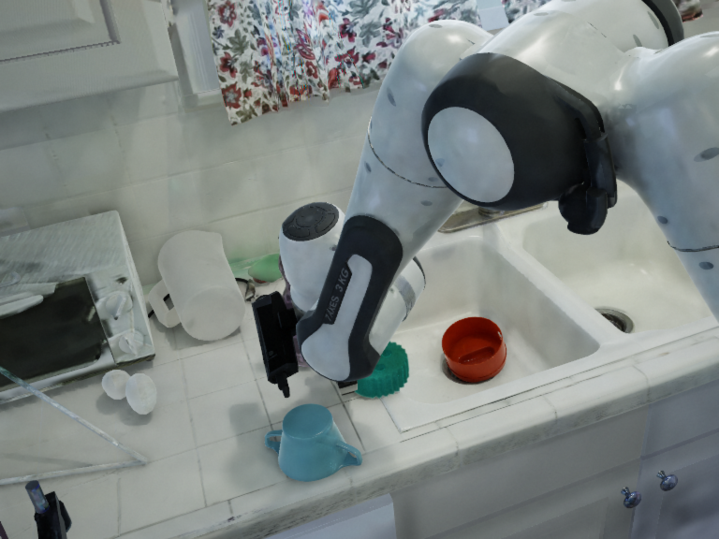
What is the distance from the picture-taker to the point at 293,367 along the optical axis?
893mm

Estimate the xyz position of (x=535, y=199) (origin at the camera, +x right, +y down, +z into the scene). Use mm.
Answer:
(111, -44, 438)

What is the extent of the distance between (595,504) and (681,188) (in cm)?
92.9

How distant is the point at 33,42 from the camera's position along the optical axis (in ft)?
2.766

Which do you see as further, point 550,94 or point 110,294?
point 110,294

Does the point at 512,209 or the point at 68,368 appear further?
the point at 68,368

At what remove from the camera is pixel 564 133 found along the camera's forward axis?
40.8cm

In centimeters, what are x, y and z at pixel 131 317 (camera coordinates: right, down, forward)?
(-36.6, 7.7, 111.6)

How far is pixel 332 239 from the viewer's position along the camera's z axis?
795mm

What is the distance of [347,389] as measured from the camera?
3.249ft

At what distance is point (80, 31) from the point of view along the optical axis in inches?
33.62

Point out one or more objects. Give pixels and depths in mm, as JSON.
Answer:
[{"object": "white ovoid", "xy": [138, 386], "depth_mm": 1033}, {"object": "red lid", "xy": [472, 343], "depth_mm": 1435}, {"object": "white container", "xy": [217, 302], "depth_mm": 1182}]

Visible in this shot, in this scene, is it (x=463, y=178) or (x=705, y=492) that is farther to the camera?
(x=705, y=492)

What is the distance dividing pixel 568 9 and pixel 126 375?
0.864 m

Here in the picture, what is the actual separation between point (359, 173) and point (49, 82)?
18.72 inches

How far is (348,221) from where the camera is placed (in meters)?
0.636

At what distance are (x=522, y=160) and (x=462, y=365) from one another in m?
0.968

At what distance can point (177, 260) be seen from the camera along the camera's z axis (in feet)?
4.095
